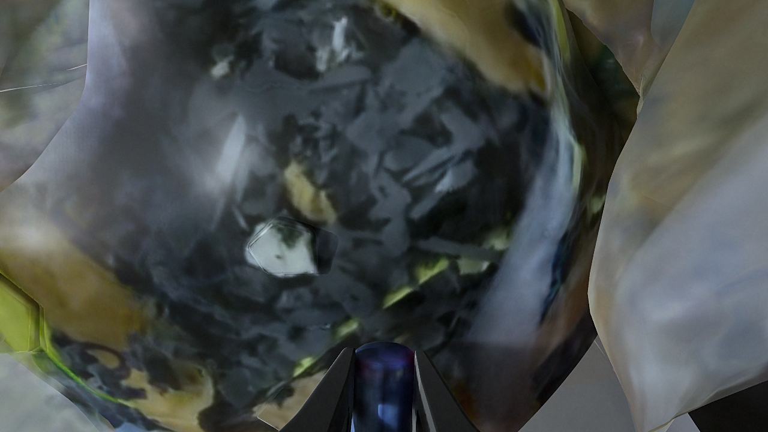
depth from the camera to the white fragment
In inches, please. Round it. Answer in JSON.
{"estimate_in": 4}

